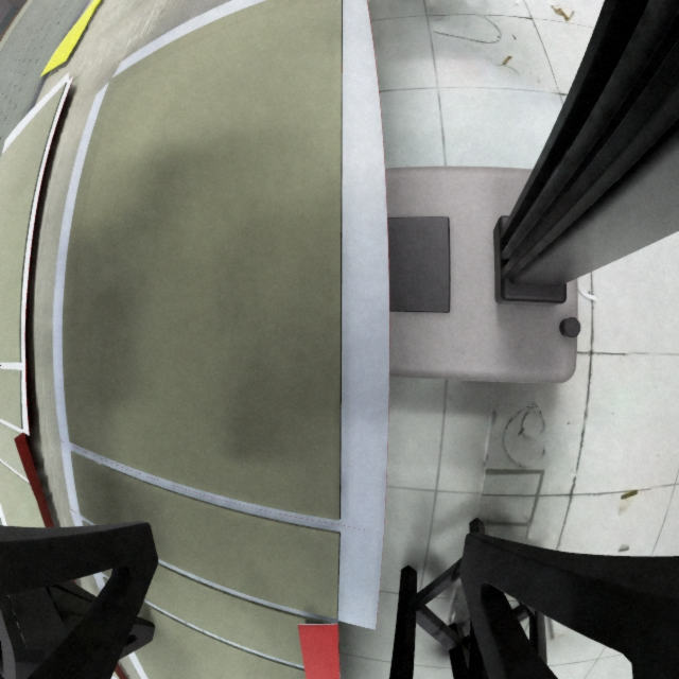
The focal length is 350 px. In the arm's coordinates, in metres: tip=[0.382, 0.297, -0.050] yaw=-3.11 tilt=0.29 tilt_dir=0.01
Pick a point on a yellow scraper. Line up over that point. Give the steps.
Yellow scraper: pixel (63, 59)
Going straight down, the gripper lands at: (336, 511)
Offset right in the image ≈ -0.284 m
Offset up in the image ≈ 0.332 m
Image right, in the arm's axes = (cos(yaw), sin(yaw)) = (cos(-3.11), sin(-3.11)) = (-1.000, -0.032)
Image up, in the arm's axes = (-sin(yaw), cos(yaw)) = (0.032, -1.000)
Move = offset right × image right + offset up × image up = -0.284 × (-1.000, -0.032) + 0.332 × (0.032, -1.000) = (0.295, -0.323) m
Goal = tip + move = (0.382, 0.297) + (0.295, -0.323) = (0.677, -0.026) m
Length of the move = √(0.295² + (-0.323)²) = 0.437 m
Already lined up (within 0.02 m)? 0.437 ≥ 0.02, so no
